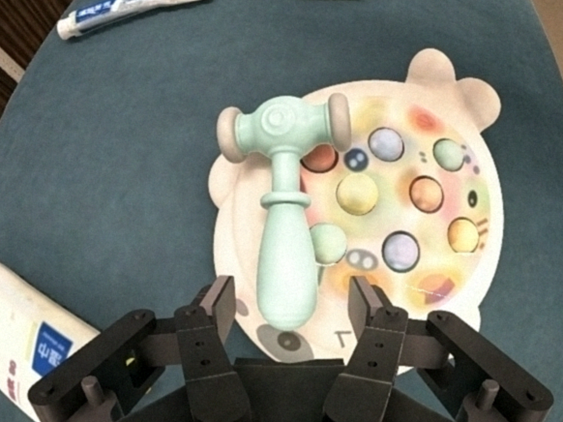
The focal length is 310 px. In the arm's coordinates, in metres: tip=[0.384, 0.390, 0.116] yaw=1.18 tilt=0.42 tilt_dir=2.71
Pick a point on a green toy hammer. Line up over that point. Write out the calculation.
Green toy hammer: pixel (288, 123)
Where the gripper would land: (291, 295)
Gap right in the image ≈ -0.001 m
Gap up in the image ≈ 0.084 m
Image right, in the arm's axes = (cos(yaw), sin(yaw)) = (cos(1.18), sin(1.18)) = (0.381, 0.925)
Image up, in the arm's axes = (-sin(yaw), cos(yaw)) = (-0.925, 0.381)
Move = gap right × image right + gap up × image up = -0.001 × (0.381, 0.925) + 0.084 × (-0.925, 0.381) = (-0.078, 0.031) m
New position = tip + move = (0.384, 0.390) + (-0.078, 0.031) = (0.306, 0.421) m
Length of the move = √((-0.078)² + 0.031²) = 0.084 m
Lined up already (within 0.02 m)? 0.084 ≥ 0.02, so no
